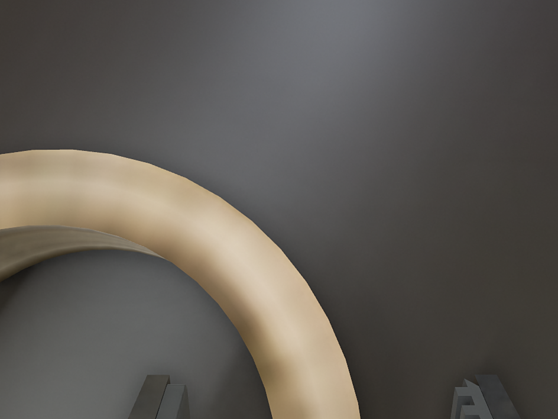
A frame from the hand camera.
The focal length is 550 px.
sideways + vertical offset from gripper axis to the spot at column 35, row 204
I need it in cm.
5 centimetres to the left; 3 centimetres up
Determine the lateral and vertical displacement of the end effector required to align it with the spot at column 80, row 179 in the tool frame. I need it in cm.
4 centimetres to the left; 3 centimetres up
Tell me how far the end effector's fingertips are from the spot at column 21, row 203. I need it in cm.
6 centimetres
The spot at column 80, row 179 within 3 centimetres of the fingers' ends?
nope
